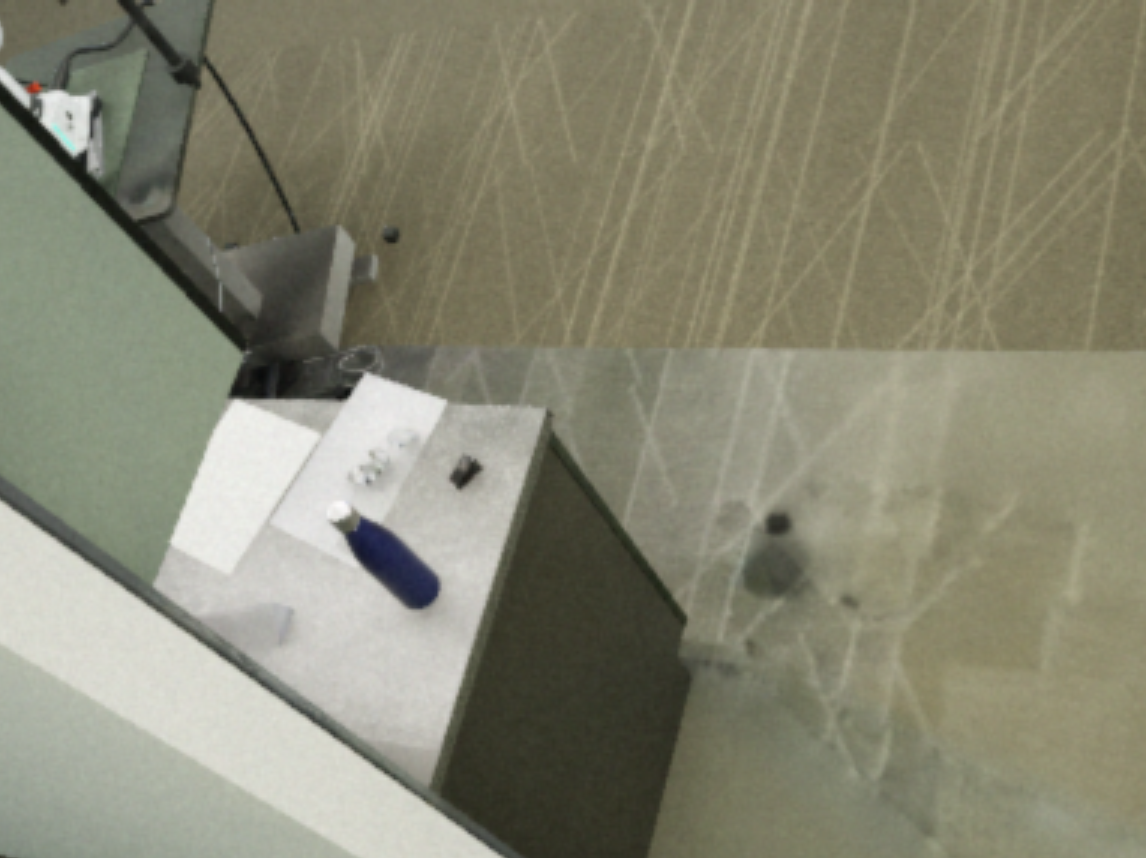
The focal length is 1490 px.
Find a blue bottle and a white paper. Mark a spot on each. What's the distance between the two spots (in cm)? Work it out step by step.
Blue bottle: at (409, 589), depth ≈ 221.0 cm
White paper: at (319, 484), depth ≈ 246.3 cm
Gap across the image ≈ 23.1 cm
Depth gap = 246.3 − 221.0 = 25.3 cm
Total distance = √(gap across the image² + depth gap²) = √(23.1² + 25.3²) = 34.3 cm
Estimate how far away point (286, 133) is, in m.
4.293
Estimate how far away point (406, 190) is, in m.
3.969
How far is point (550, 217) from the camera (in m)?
3.700
